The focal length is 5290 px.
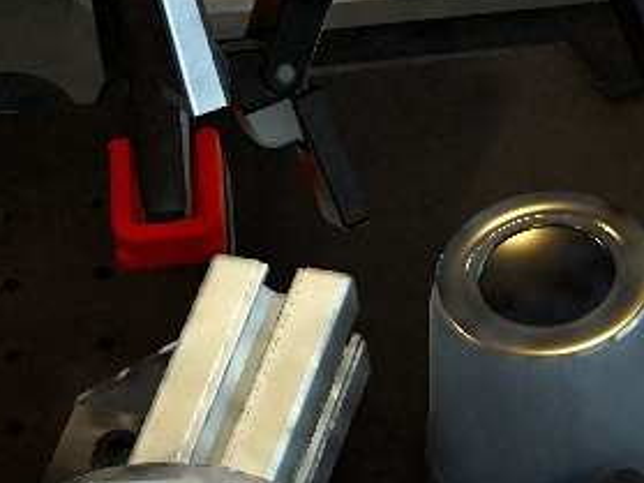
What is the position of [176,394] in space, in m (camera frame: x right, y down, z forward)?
(-0.037, 0.039, 1.350)

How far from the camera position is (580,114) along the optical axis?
1.468 meters

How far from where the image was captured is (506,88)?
4.849 feet

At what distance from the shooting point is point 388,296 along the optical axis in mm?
1432

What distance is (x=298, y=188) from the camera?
1.463 metres

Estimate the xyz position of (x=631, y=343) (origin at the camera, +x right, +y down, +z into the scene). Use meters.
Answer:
(0.077, 0.025, 1.321)

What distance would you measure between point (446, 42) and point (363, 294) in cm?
21.3

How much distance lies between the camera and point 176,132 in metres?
1.435

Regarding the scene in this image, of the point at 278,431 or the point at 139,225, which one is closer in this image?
the point at 278,431

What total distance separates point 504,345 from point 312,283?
0.235 feet

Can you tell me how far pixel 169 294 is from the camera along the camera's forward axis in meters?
1.428

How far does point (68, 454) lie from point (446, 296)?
12.1 centimetres

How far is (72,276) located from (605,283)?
0.175m

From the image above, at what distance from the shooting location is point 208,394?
1350mm

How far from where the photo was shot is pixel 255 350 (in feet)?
4.504

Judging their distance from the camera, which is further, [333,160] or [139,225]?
[139,225]
